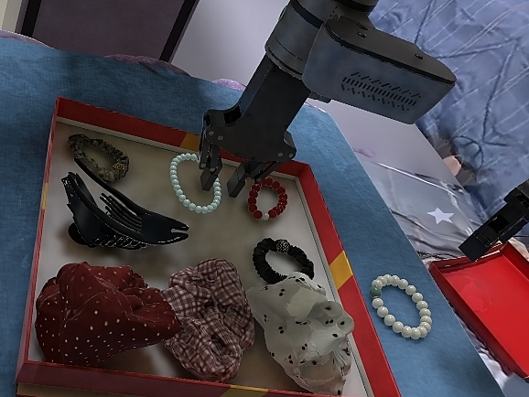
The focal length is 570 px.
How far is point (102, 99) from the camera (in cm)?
58.4
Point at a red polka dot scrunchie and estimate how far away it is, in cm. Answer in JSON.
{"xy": [124, 314], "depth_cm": 32.6}
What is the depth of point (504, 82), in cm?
159.7
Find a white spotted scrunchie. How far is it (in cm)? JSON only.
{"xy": [308, 356], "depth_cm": 39.0}
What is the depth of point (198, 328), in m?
0.375
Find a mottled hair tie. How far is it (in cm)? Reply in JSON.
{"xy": [118, 169], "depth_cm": 49.7}
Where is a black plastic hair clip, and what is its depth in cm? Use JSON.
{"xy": [90, 219], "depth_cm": 43.6}
